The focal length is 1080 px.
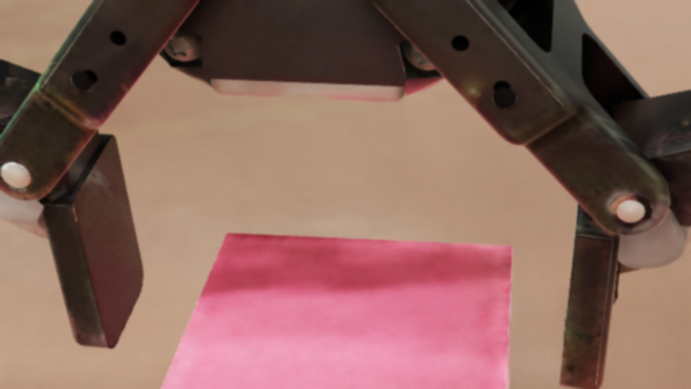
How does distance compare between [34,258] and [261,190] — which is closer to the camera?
[34,258]

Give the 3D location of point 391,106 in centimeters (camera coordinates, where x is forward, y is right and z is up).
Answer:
(39.4, 1.7, 3.2)

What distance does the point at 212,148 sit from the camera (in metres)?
0.38

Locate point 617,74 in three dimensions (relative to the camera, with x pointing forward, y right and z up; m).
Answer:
(0.176, 0.044, 0.020)

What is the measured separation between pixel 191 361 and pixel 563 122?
0.08m

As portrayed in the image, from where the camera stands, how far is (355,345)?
0.644ft

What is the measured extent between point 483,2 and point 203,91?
10.93 inches

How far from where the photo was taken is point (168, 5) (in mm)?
152

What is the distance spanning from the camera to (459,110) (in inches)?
15.29

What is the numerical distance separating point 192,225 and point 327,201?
0.04 metres

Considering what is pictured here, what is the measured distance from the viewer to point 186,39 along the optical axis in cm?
16.4

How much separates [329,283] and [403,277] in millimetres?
14

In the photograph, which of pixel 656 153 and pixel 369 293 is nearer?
pixel 656 153

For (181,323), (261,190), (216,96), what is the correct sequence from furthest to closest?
(216,96), (261,190), (181,323)

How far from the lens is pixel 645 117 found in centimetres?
17.1

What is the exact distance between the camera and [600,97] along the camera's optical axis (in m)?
0.18

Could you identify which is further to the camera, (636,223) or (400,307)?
(400,307)

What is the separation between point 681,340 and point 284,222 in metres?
0.12

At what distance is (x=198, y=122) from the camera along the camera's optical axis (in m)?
0.39

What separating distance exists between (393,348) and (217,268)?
0.04 metres

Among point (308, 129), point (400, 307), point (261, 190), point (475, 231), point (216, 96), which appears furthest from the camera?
point (216, 96)

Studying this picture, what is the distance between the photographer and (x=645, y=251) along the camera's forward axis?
0.17 meters

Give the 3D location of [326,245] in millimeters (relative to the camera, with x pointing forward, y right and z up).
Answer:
(223, -4, -11)
